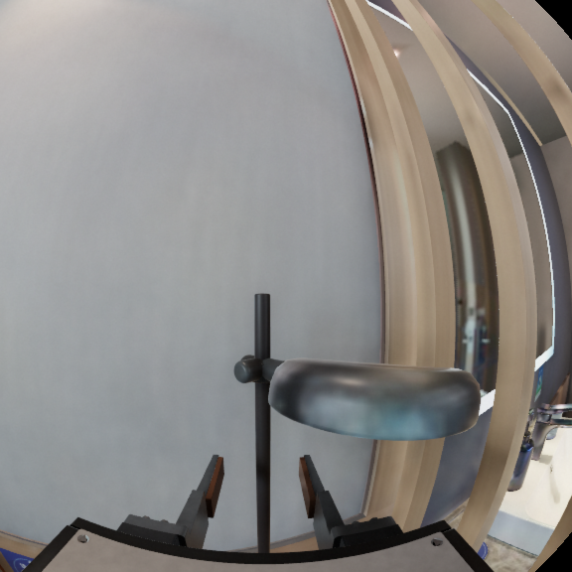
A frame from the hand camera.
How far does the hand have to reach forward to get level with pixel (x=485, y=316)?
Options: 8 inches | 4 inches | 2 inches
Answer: 8 inches
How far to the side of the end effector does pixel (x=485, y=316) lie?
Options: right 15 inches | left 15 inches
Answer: right 15 inches
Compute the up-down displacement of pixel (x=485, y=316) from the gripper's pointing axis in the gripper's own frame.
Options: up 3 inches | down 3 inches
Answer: up 3 inches
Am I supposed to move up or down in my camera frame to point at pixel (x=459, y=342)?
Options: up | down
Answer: up
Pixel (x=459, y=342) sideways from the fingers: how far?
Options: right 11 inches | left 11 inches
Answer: right 11 inches
